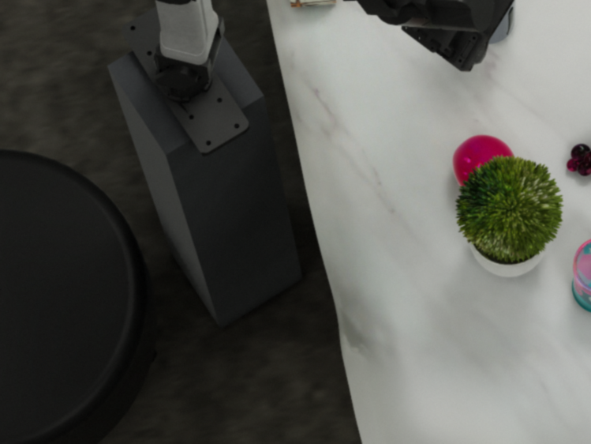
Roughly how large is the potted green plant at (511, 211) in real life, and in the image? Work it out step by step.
Actual span ≈ 12.0 cm
Endpoints: (467, 240), (556, 183)
Span in the image = √((556 − 467)² + (240 − 183)²) = 106 px
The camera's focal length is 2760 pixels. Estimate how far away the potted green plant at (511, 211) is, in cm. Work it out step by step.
Distance = focal length × actual span ÷ span in the image = 2760 × 12.0 ÷ 106 = 312.5 cm
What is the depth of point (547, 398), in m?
3.202
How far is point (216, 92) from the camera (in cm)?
335.3
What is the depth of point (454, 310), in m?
3.247
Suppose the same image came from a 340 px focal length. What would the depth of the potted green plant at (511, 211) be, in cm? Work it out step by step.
Distance = focal length × actual span ÷ span in the image = 340 × 12.0 ÷ 106 = 38.5 cm
